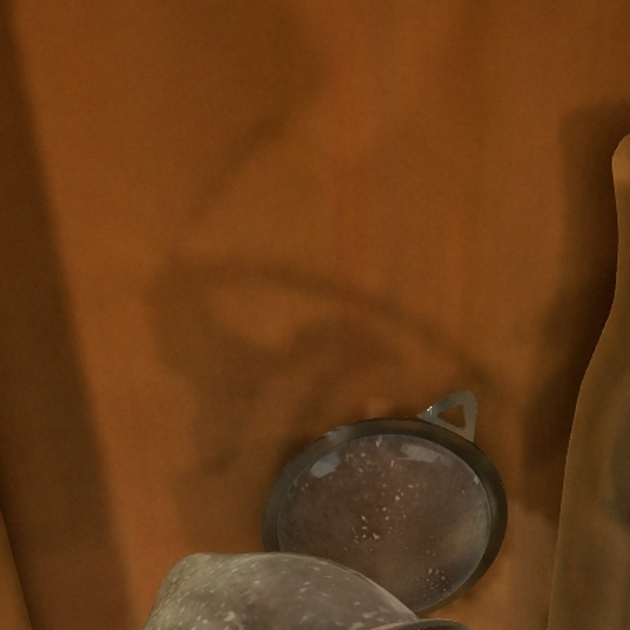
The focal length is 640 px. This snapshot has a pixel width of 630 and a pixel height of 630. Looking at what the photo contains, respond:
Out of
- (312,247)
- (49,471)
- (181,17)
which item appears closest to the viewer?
(181,17)

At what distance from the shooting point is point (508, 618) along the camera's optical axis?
21.8 centimetres

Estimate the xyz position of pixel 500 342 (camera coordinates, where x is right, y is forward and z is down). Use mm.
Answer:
(53, 183, 8)

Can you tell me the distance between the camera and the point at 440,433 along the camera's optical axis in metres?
0.19

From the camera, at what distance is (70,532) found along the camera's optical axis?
200 mm

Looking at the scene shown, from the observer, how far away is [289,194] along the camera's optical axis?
0.547ft

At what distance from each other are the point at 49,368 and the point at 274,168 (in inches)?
3.39

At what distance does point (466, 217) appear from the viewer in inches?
6.72

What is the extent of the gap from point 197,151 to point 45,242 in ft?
0.16

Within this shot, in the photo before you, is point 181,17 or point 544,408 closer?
point 181,17

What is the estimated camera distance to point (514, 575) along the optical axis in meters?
0.21

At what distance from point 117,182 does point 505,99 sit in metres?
0.10

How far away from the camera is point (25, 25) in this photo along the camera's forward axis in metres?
0.15

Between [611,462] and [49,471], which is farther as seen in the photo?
[49,471]

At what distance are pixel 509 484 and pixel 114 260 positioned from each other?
136 mm

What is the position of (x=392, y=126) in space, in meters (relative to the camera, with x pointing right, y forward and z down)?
(0.020, 0.162, -0.048)

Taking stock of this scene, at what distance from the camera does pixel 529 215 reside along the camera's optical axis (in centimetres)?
17.1
